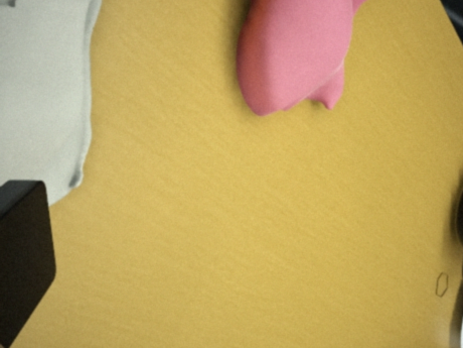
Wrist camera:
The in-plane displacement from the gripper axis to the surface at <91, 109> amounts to 10.2 cm left and 3.2 cm down.
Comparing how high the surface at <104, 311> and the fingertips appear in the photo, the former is lower.
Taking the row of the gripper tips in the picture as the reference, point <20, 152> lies above it.
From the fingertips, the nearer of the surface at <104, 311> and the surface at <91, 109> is the surface at <91, 109>.
